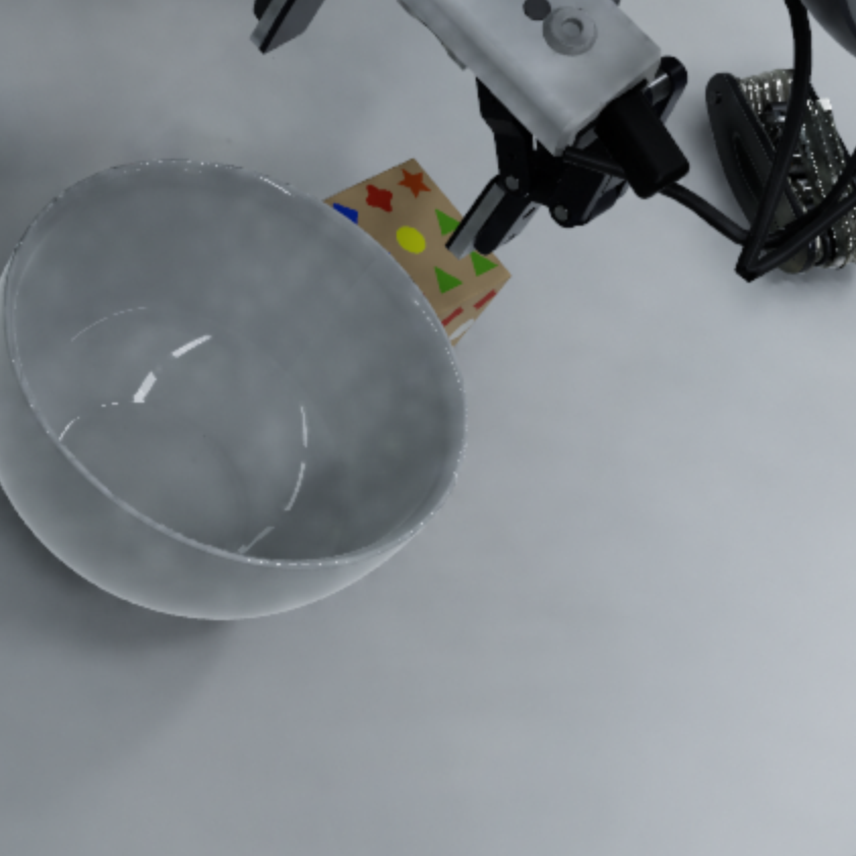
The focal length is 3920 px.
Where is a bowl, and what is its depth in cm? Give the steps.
Pixel: (285, 411)
Endpoints: (34, 217), (379, 562)
Size in pixels = sqrt((379 - 34)**2 + (562 - 217)**2) = 488 px
True size ~ 14.9 cm
Distance from the camera = focal length * true size / size in pixels = 3920 * 14.9 / 488 = 119.7 cm
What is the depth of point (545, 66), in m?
1.073
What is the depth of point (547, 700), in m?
1.281
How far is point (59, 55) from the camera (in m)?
1.341
